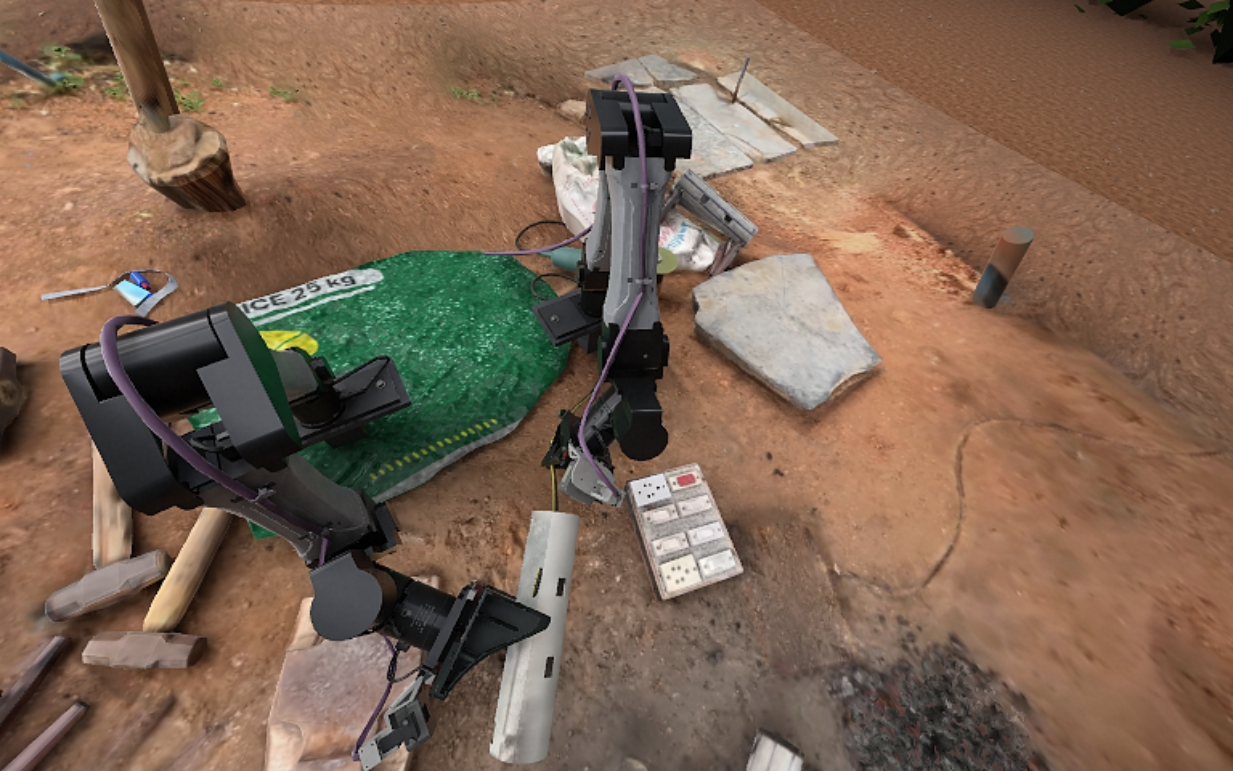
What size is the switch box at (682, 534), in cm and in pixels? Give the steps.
Physical span ≈ 19.0 cm
Edge pixels: (661, 470), (700, 587)
Apparent span = √((700 - 661)² + (587 - 470)²) = 123 px
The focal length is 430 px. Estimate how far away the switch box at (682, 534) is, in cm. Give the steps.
Depth = focal length × physical span / apparent span = 430 × 19.0 / 123 = 66.4 cm
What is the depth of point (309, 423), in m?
0.62
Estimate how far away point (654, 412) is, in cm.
48.5
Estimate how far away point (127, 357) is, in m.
0.28
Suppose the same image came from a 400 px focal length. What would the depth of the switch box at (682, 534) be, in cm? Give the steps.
Depth = focal length × physical span / apparent span = 400 × 19.0 / 123 = 61.8 cm
